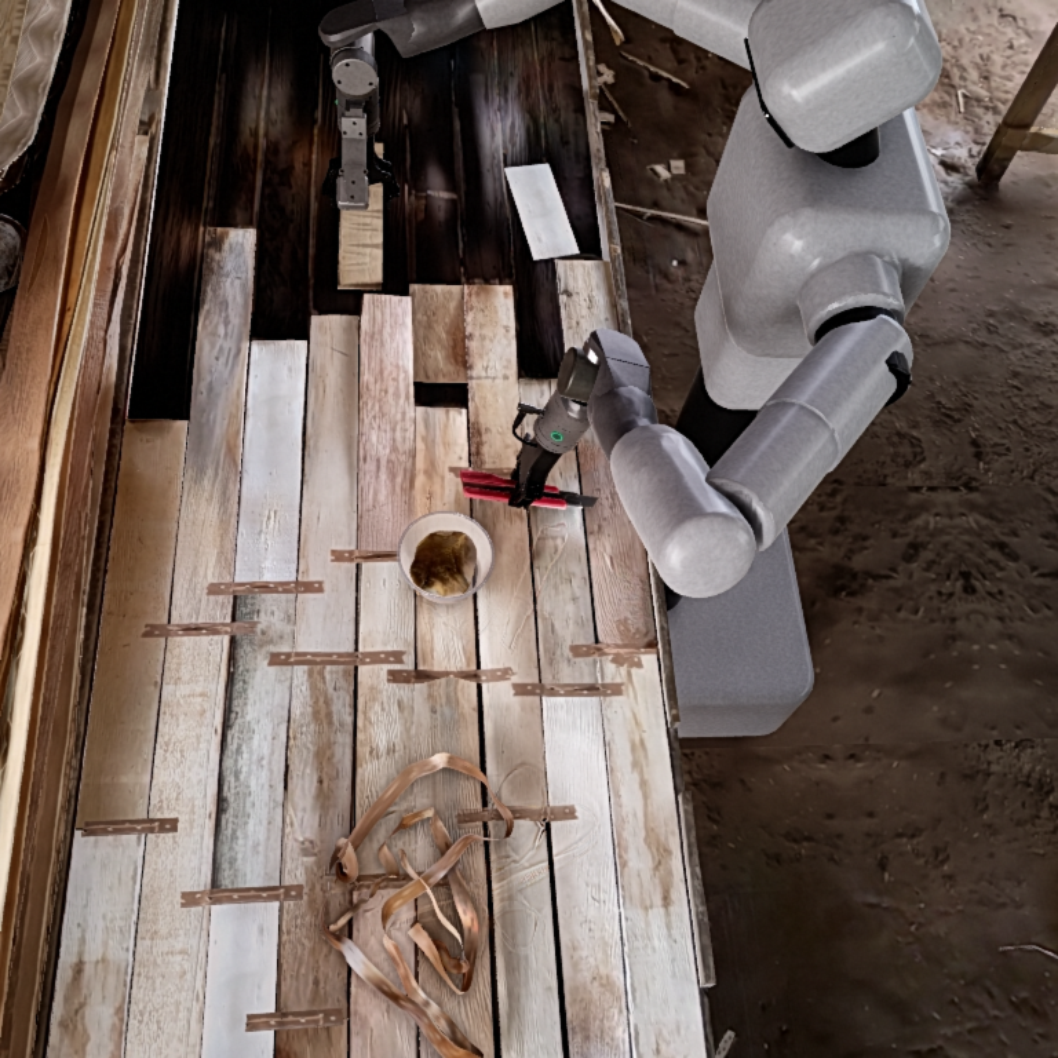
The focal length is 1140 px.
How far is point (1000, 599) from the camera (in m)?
2.495
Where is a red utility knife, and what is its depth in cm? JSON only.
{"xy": [493, 482], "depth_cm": 147.9}
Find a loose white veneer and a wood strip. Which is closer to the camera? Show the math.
Loose white veneer: pixel (533, 189), depth ≈ 178.9 cm
Wood strip: pixel (386, 382), depth ≈ 157.2 cm
Comparison: 157.2 < 178.9
Closer to the camera: wood strip
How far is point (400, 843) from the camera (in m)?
1.291
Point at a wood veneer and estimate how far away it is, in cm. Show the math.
Pixel: (441, 358)
Opposite edges: (412, 334), (465, 332)
Span in pixels = √((465 − 412)² + (334 − 332)²) = 53 px
Physical span ≈ 7.7 cm
Distance = focal length × physical span / span in pixels = 1140 × 7.7 / 53 = 165.6 cm
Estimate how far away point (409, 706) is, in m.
1.369
